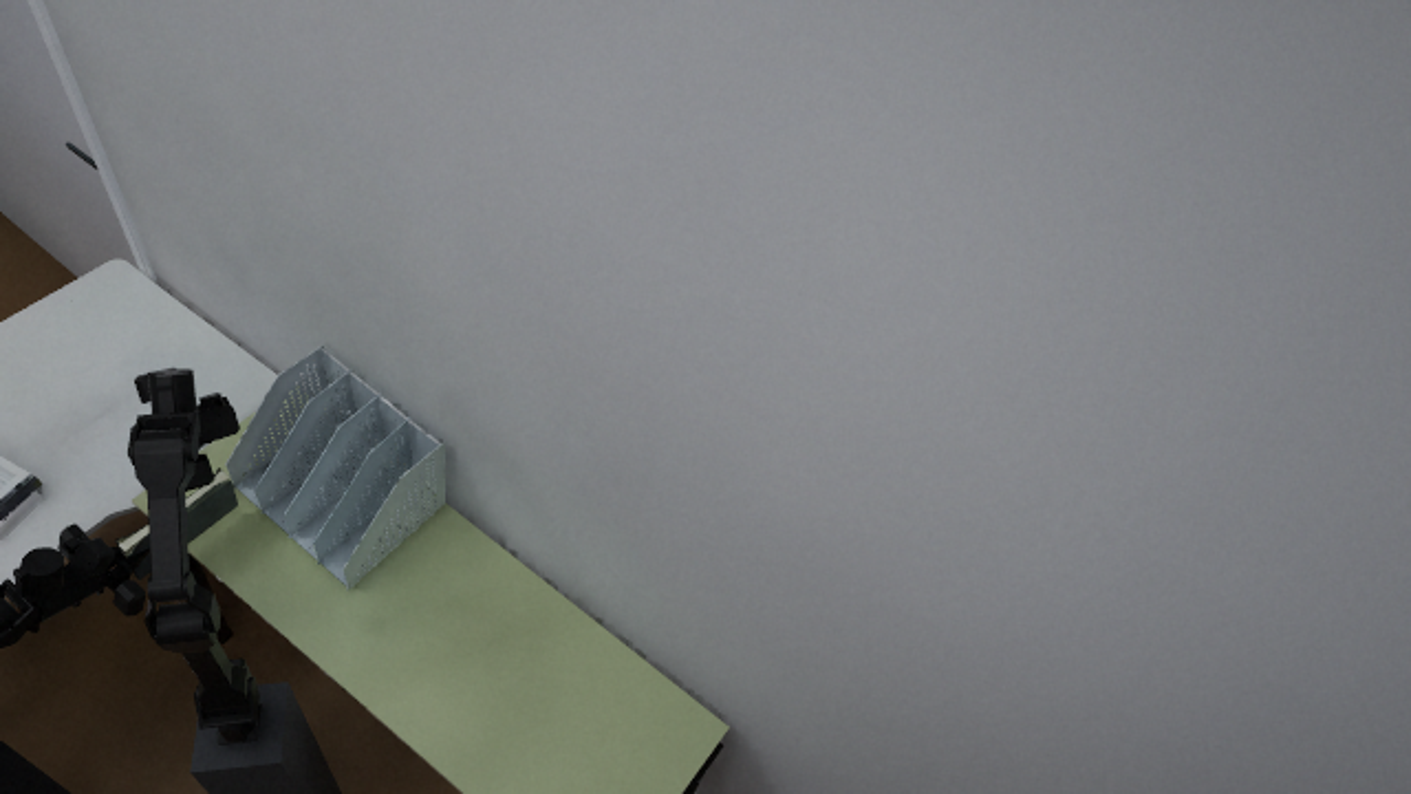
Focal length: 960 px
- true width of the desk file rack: 0.4 m
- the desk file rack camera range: 1.8 m
